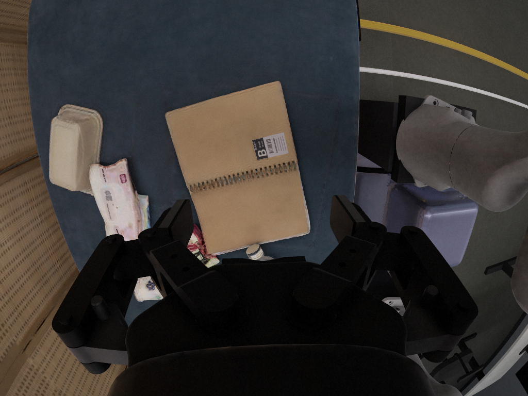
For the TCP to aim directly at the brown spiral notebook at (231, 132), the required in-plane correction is forty-seven millimetres to the left and two millimetres up.
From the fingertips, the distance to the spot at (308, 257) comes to four hundred fourteen millimetres.
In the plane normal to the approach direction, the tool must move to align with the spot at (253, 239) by twelve millimetres to the left and two hundred ten millimetres down.
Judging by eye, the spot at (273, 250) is five hundred twenty-eight millimetres from the camera.
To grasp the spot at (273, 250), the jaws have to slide right.
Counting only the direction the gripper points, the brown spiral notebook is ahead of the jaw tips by two hundred ninety-nine millimetres.
